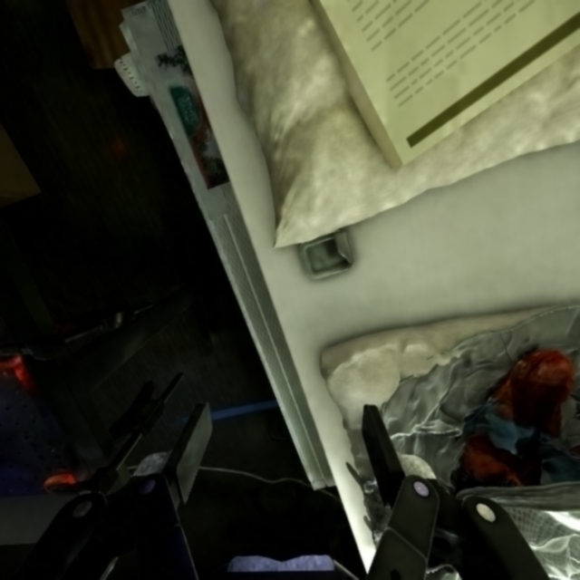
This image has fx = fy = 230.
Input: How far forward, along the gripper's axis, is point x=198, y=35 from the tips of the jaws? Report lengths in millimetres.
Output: Approximately 135 millimetres.
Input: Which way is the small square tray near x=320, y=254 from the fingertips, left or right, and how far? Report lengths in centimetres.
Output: For the small square tray near x=320, y=254: 3.5 centimetres right.
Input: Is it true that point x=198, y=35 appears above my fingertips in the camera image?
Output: Yes.
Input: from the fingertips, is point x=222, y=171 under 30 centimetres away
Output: No.
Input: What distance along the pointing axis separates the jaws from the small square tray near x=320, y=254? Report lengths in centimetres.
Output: Close to 13.4 centimetres.
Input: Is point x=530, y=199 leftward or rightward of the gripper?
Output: For point x=530, y=199, it's right.
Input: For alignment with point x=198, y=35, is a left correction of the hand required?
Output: Yes.
